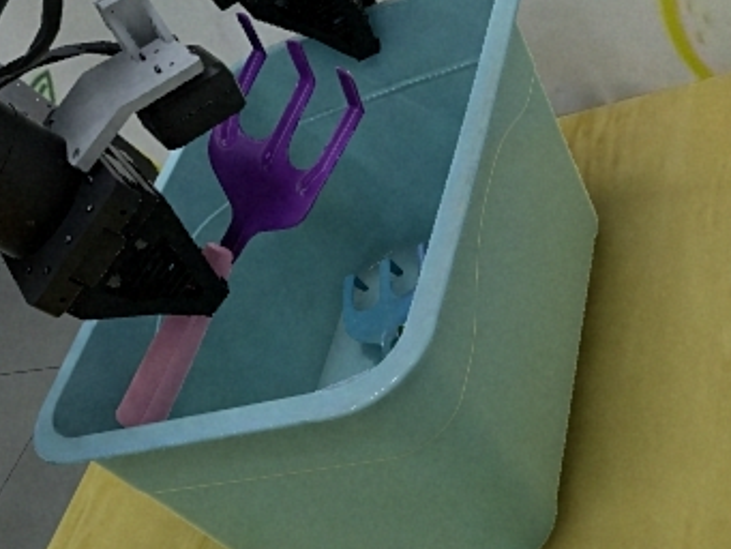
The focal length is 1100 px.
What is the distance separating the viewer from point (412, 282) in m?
0.767

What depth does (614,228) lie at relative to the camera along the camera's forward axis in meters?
0.701

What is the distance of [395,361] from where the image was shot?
442mm

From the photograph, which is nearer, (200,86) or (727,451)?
(200,86)

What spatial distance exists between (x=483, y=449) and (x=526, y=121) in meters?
0.204

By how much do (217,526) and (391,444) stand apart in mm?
148

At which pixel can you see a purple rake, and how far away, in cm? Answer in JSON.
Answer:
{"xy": [269, 185], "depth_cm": 54.5}

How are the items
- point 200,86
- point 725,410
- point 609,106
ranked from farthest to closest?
1. point 609,106
2. point 725,410
3. point 200,86

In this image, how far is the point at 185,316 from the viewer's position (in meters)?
0.548

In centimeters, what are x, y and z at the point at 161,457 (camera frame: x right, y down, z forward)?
(-9.7, 8.8, 52.6)

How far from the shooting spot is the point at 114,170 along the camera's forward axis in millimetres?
476

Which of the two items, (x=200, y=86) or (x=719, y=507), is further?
(x=719, y=507)

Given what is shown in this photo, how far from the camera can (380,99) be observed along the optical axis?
71.9cm

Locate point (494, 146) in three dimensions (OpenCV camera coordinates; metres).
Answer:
(0.066, -0.064, 0.564)

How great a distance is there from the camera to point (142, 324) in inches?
24.58

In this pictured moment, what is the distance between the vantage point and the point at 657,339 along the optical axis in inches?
24.26

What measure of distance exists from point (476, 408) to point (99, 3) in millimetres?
243

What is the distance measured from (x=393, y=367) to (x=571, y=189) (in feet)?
0.880
